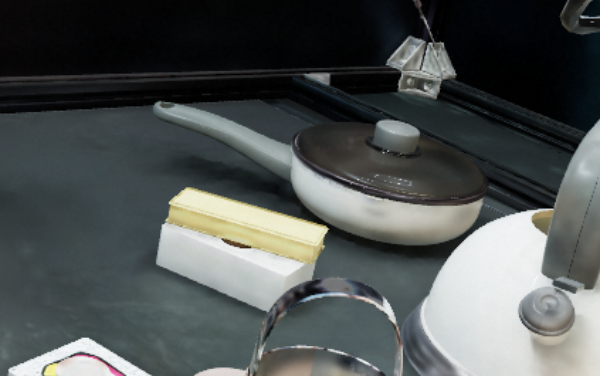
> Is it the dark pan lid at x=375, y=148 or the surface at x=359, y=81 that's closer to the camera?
dark pan lid at x=375, y=148
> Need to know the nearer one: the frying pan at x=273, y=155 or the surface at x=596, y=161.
surface at x=596, y=161
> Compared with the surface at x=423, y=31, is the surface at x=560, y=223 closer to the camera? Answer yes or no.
yes
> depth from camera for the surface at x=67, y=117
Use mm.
672
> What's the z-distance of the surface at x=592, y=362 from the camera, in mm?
402
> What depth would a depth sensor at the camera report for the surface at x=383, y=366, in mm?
441
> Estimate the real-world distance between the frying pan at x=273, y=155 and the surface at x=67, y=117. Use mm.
164
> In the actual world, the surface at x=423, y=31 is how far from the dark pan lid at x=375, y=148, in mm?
388
